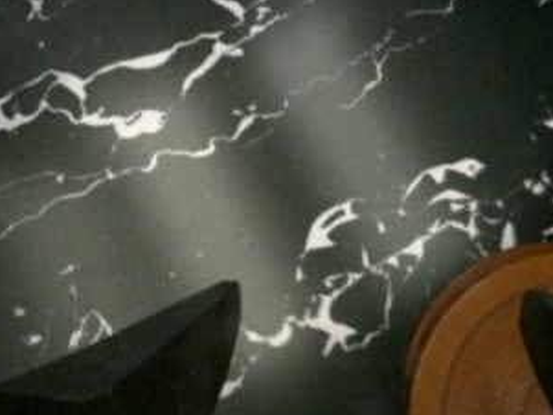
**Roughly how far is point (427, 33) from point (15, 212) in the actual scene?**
Close to 18.3 cm.

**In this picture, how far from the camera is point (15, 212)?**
Depth: 19.1 cm.

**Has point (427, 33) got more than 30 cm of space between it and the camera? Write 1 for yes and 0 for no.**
0

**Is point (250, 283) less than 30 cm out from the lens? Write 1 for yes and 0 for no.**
1

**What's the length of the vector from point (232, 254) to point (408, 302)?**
approx 7.0 cm

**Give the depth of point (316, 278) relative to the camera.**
Around 16.9 cm.

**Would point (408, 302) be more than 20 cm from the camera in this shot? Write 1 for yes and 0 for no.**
0

